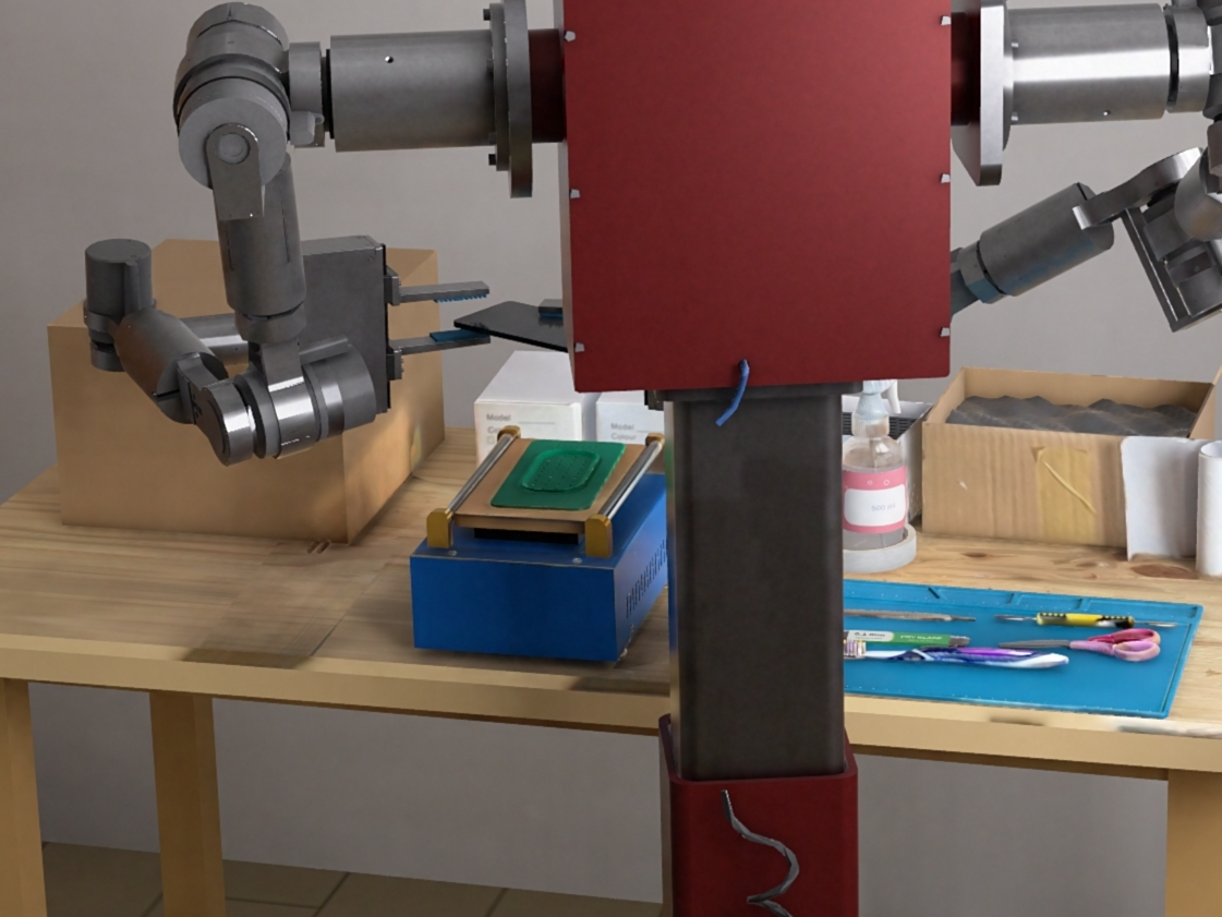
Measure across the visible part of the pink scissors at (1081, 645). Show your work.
Physical span: about 12.8 cm
Opposite edges: (998, 645), (1158, 645)
Span in the image = 1158 - 998 = 160 px
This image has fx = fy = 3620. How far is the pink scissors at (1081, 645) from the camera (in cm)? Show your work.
Depth = focal length * physical span / span in the image = 3620 * 12.8 / 160 = 289.6 cm
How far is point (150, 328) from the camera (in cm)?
282.4
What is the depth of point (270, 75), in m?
2.496
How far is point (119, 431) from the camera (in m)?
3.258
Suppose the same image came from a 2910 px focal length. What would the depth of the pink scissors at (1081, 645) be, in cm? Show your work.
Depth = focal length * physical span / span in the image = 2910 * 12.8 / 160 = 232.8 cm
